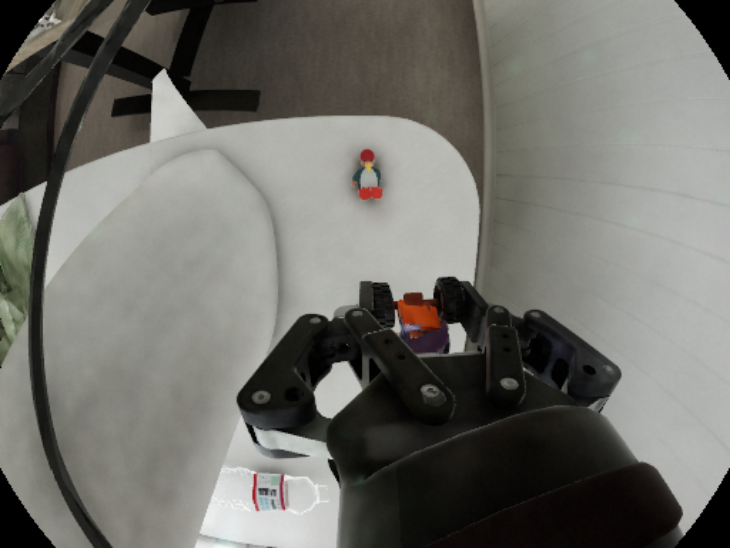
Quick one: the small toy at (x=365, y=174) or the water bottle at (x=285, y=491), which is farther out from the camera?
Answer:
Looking at the water bottle at (x=285, y=491) and the small toy at (x=365, y=174), the one further back is the water bottle.
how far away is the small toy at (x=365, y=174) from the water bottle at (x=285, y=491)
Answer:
The distance separating the water bottle at (x=285, y=491) and the small toy at (x=365, y=174) is roughly 35.8 cm.
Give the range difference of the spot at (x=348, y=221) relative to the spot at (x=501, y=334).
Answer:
Subtracting the depth of the spot at (x=501, y=334) from that of the spot at (x=348, y=221) gives 11.5 cm.
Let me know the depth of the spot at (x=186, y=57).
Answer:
The spot at (x=186, y=57) appears at a camera distance of 59.8 cm.
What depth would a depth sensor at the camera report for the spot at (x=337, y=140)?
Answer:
In camera coordinates, the spot at (x=337, y=140) has a depth of 19.3 cm.
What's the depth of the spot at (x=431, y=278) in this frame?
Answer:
The camera's distance to the spot at (x=431, y=278) comes out to 23.4 cm.
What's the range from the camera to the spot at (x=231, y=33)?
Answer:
Relative to the camera, the spot at (x=231, y=33) sits at a depth of 68.4 cm.
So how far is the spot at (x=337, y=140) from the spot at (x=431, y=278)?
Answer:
The estimated distance from the spot at (x=431, y=278) to the spot at (x=337, y=140) is 13.4 cm.
